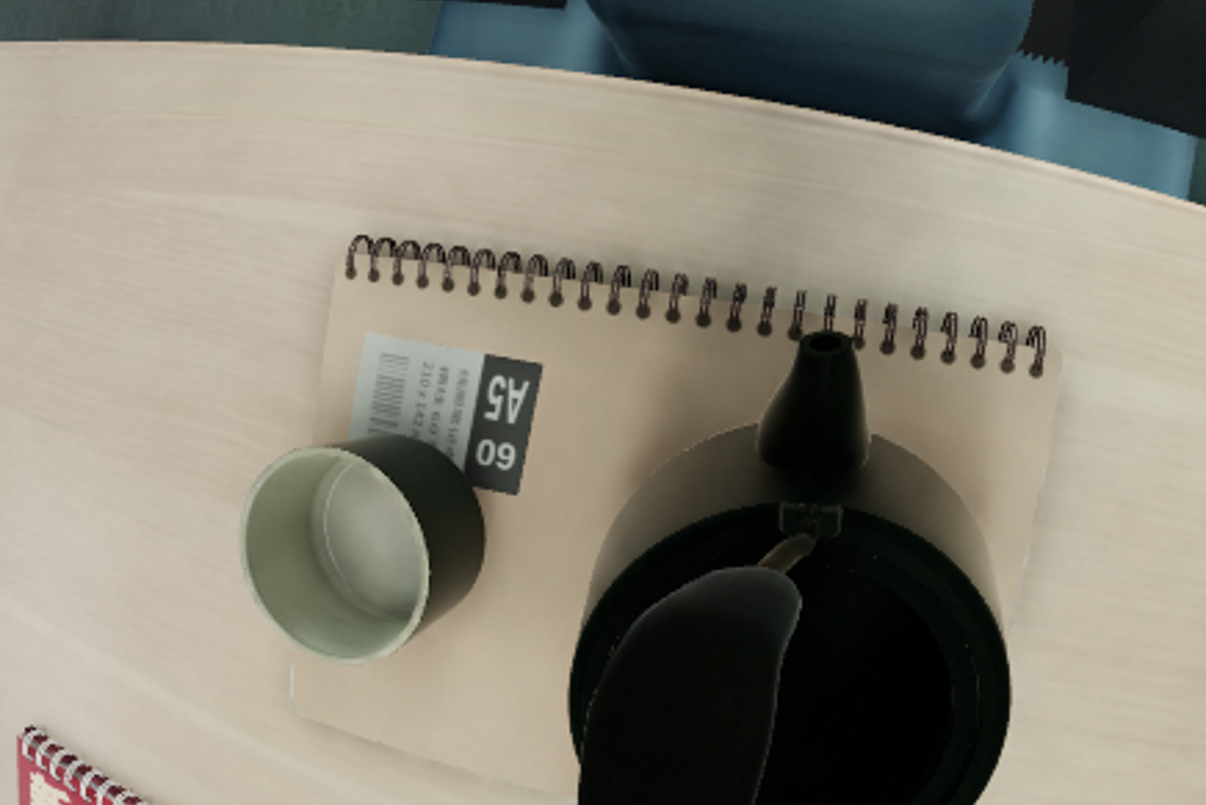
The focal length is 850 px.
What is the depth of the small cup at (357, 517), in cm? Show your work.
Physical span ≈ 5.5 cm
Edges: (345, 439), (381, 658)
Apparent span = √((381 - 345)² + (658 - 439)²) = 222 px
Distance = focal length × physical span / apparent span = 850 × 5.5 / 222 = 21.1 cm
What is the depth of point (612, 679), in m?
0.075
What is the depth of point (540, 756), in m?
0.230
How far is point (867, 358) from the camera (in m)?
0.210
